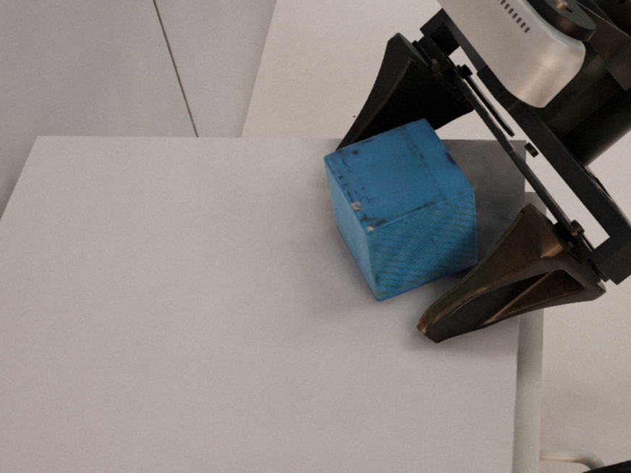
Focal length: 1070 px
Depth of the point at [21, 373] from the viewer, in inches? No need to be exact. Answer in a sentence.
The depth is 19 inches.
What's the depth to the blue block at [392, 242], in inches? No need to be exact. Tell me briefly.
18 inches from the camera.
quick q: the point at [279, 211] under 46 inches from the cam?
yes
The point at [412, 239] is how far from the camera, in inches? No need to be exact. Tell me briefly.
Approximately 18 inches.
